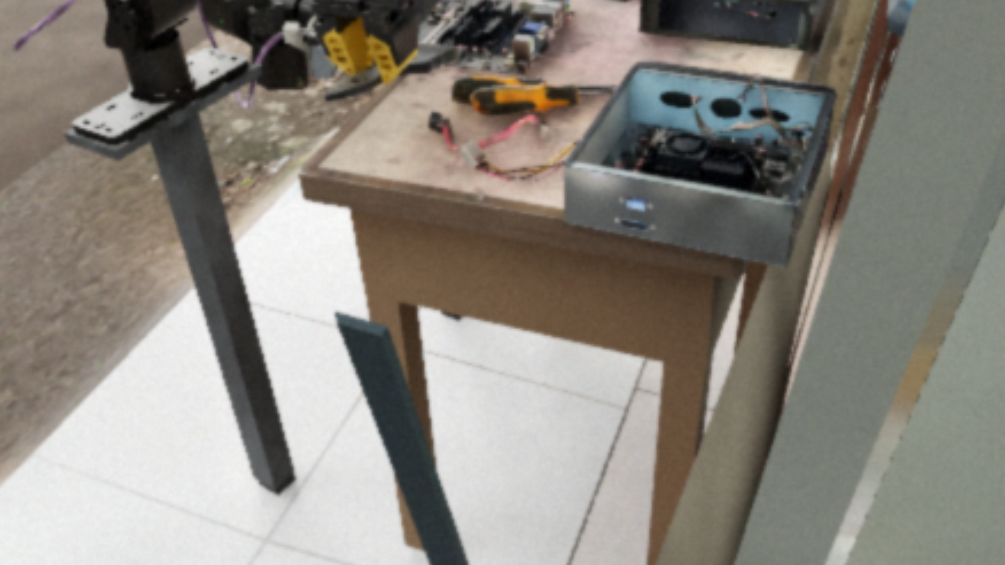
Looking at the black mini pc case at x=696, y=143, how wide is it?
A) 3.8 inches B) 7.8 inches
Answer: B
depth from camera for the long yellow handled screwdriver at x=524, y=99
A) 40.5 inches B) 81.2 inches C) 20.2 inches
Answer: A
